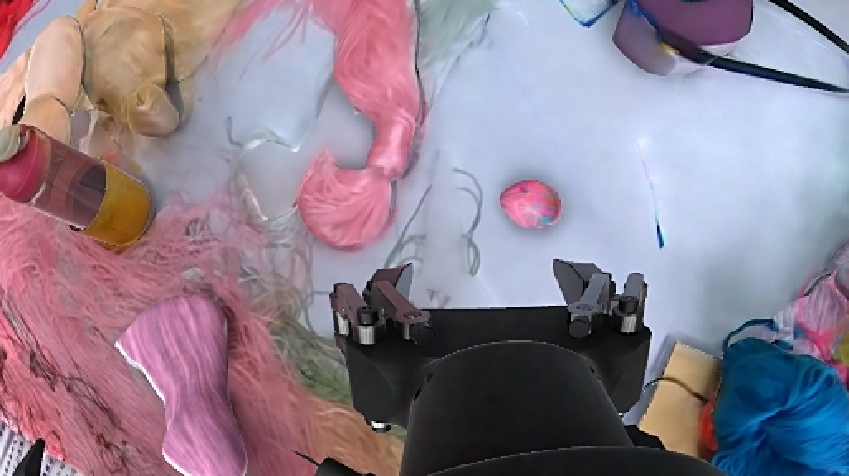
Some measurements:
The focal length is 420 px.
Aligning the TCP with pixel (237, 356) requires a shift to the left.
Aligning the TCP with the bottle at (71, 176) requires a shift to the left.
Aligning the TCP with pixel (106, 98) requires a shift to the left.
Aligning the TCP with pixel (773, 334) requires a shift to the right.
Moving straight along its axis, the tool tip reaches the level of the bottle at (71, 176) after 2.6 cm.
